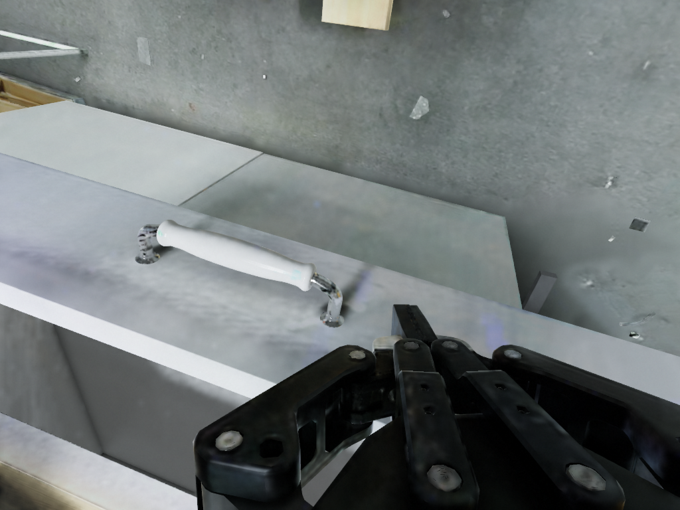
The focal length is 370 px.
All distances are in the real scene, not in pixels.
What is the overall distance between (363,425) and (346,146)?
37.05 inches

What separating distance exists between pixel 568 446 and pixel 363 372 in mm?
53

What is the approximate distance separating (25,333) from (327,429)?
0.45 meters

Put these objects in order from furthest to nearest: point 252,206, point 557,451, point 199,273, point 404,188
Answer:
point 404,188, point 252,206, point 199,273, point 557,451

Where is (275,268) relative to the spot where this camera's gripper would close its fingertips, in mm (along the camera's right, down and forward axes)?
(-65, -24, 42)

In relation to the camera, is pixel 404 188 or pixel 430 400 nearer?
pixel 430 400

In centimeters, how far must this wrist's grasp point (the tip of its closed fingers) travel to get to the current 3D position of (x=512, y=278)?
54.1

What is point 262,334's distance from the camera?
209 millimetres

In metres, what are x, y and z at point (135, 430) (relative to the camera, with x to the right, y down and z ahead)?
(-0.285, 0.246, 0.520)

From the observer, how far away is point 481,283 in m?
0.61

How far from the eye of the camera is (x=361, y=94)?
0.92m

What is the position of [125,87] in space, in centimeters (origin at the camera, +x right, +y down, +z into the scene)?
(-63.1, -49.2, 109.5)

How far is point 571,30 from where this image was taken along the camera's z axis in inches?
29.20

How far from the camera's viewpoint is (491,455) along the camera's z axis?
79 mm

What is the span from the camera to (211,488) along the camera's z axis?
0.250 feet

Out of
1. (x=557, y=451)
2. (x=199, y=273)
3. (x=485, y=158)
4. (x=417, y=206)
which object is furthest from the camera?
(x=485, y=158)

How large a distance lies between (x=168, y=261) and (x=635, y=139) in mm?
969

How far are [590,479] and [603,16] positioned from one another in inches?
37.12

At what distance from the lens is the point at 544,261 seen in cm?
99.8

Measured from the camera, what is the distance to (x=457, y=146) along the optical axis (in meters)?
0.91

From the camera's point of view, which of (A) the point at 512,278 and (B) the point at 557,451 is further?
(A) the point at 512,278

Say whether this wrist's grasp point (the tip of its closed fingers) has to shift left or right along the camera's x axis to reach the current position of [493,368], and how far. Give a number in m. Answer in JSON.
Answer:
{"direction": "right", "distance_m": 0.021}

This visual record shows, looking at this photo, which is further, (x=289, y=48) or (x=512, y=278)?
(x=289, y=48)

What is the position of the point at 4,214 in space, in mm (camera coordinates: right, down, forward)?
(-236, -28, 262)

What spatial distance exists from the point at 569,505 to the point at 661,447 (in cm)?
3.5

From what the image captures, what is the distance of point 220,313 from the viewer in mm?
216

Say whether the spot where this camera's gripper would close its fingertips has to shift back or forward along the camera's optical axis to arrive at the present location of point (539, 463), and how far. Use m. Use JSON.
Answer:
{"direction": "back", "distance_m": 0.099}
